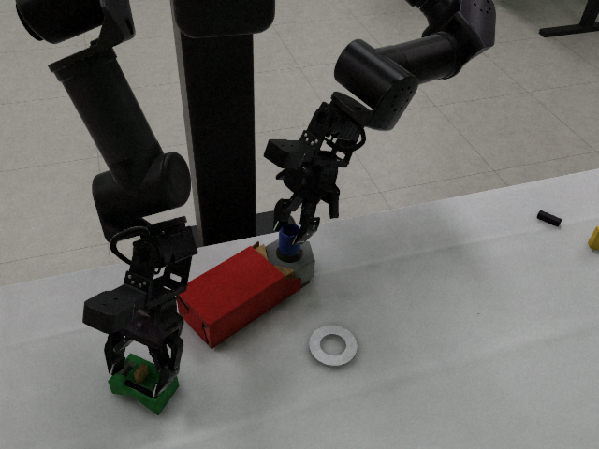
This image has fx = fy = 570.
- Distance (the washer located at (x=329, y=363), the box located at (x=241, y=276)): 211mm
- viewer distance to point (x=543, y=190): 1299mm
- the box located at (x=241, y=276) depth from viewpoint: 987mm
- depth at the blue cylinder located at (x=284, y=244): 1012mm
